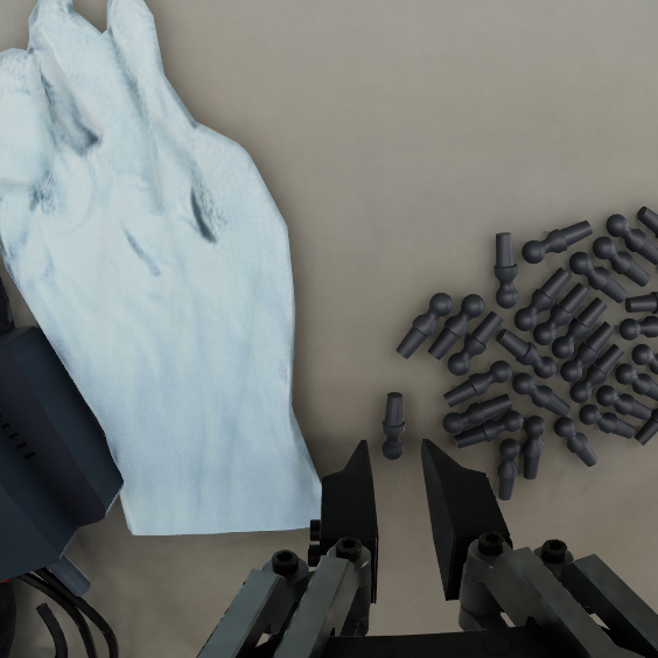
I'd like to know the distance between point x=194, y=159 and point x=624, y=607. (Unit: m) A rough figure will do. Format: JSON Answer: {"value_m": 0.15}
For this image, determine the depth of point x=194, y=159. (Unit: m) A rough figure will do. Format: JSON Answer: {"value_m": 0.16}
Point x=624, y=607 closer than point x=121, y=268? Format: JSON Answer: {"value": true}
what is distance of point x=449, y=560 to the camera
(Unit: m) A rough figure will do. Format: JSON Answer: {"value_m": 0.13}
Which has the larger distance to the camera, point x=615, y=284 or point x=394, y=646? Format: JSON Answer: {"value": "point x=615, y=284"}
